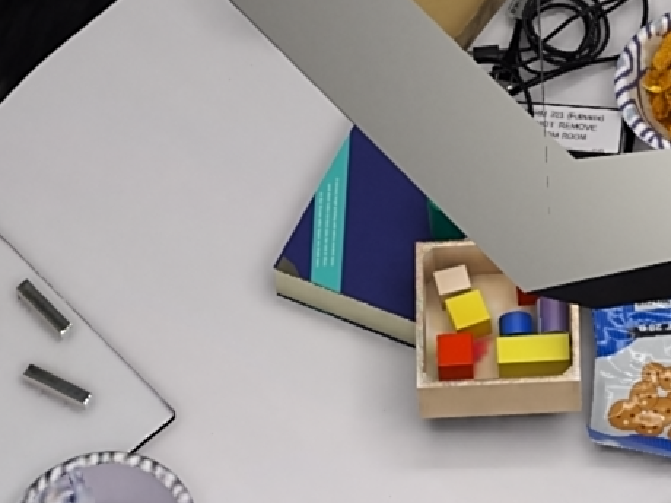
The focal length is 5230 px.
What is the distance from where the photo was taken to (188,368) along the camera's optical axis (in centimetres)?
432.5

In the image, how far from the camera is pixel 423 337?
421.8 centimetres

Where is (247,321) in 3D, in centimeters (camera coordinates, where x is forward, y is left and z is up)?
(434.3, 7.3, -5.8)

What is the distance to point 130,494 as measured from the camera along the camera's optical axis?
167.55 inches

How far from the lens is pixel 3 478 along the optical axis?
427.9cm

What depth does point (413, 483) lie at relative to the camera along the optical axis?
4.261 metres

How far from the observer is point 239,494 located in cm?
426.6

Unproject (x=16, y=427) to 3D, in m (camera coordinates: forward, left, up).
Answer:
(4.301, 0.262, -0.145)

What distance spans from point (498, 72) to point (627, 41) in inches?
5.01

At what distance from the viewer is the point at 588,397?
428.9 cm

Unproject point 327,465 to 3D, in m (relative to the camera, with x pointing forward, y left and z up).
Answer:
(4.274, 0.007, -0.175)

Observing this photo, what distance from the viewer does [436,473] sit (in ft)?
13.990

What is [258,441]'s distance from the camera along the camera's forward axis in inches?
168.84
